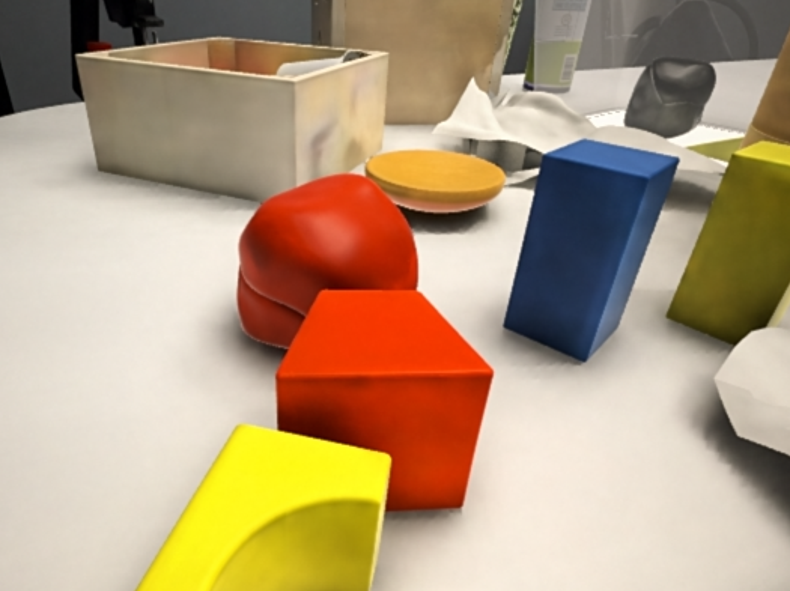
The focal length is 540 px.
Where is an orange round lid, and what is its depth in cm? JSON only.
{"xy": [464, 175], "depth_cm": 26.9}
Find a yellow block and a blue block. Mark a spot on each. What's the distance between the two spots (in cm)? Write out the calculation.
Yellow block: at (747, 275), depth ≈ 17.3 cm
Blue block: at (566, 236), depth ≈ 16.0 cm
Offset across the image ≈ 6.4 cm
Depth offset = 17.3 - 16.0 = 1.3 cm
Distance = sqrt(offset across the image^2 + depth offset^2) = sqrt(6.4^2 + 1.3^2) = 6.5 cm
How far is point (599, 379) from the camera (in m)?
0.165
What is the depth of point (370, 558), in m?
0.094
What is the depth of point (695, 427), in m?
0.149
